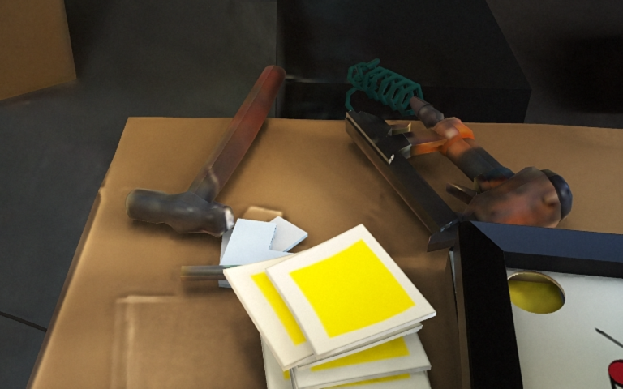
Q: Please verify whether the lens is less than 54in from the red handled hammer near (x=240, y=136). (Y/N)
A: Y
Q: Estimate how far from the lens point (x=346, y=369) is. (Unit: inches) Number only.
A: 21.9
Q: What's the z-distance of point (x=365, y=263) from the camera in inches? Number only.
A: 24.0
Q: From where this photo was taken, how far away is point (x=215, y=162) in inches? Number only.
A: 30.7
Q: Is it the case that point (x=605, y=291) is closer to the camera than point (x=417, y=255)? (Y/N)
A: Y
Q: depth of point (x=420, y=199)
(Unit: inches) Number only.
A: 29.1
